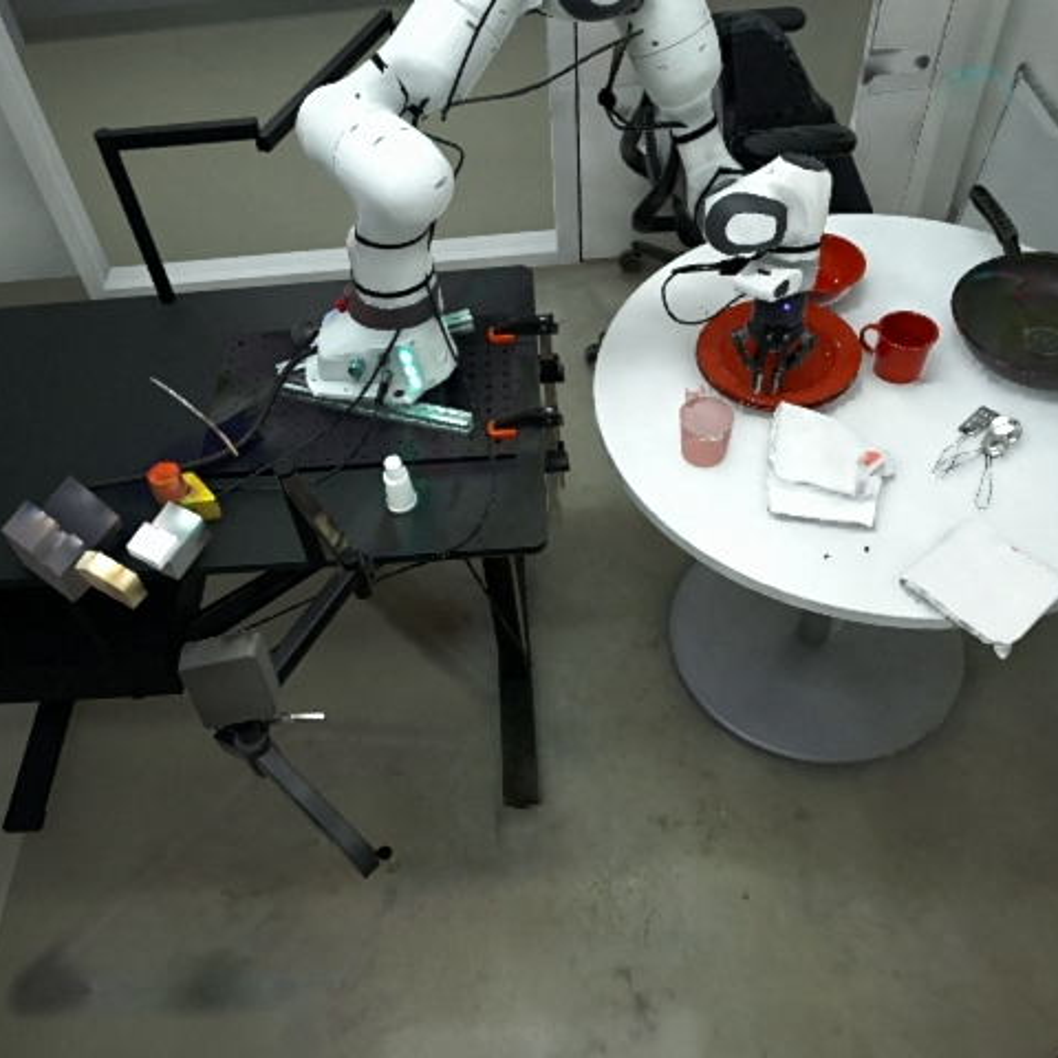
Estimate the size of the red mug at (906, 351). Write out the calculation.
Real span ≈ 10.9 cm
Edges: (888, 314), (919, 376)
Apparent span = √((919 − 888)² + (376 − 314)²) = 69 px
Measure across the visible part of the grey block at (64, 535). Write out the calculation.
Real span ≈ 13.2 cm
Edges: (33, 573), (96, 497)
Apparent span = √((96 − 33)² + (573 − 497)²) = 99 px
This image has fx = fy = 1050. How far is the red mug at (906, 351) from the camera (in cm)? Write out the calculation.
Distance from the camera = focal length × real span ÷ apparent span = 1050 × 10.9 ÷ 69 = 165.9 cm
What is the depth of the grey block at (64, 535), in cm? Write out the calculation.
Distance from the camera = focal length × real span ÷ apparent span = 1050 × 13.2 ÷ 99 = 140.0 cm
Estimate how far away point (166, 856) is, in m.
2.06
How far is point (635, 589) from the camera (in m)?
2.36
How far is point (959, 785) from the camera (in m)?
2.00
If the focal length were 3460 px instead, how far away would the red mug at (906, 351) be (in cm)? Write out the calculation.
Distance from the camera = focal length × real span ÷ apparent span = 3460 × 10.9 ÷ 69 = 546.6 cm
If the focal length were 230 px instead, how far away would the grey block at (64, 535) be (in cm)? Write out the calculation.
Distance from the camera = focal length × real span ÷ apparent span = 230 × 13.2 ÷ 99 = 30.7 cm
